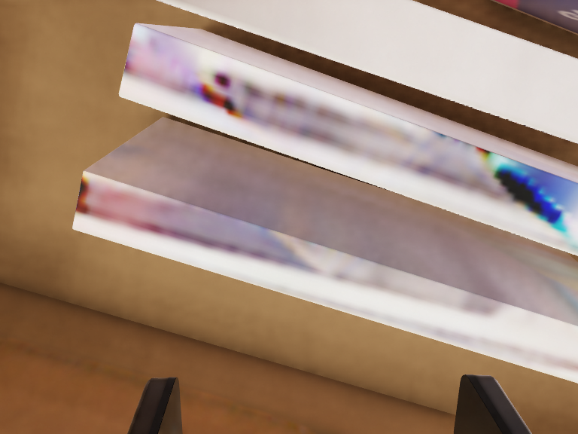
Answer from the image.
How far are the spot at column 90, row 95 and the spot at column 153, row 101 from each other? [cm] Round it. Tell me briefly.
Estimated: 12 cm.
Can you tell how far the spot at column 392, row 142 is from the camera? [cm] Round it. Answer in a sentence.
Its depth is about 14 cm.
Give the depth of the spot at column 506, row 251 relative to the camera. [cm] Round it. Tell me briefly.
Estimated at 22 cm.
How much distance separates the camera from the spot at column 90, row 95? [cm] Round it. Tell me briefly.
Estimated at 23 cm.
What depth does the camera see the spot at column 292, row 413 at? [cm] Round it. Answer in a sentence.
I'd estimate 25 cm.
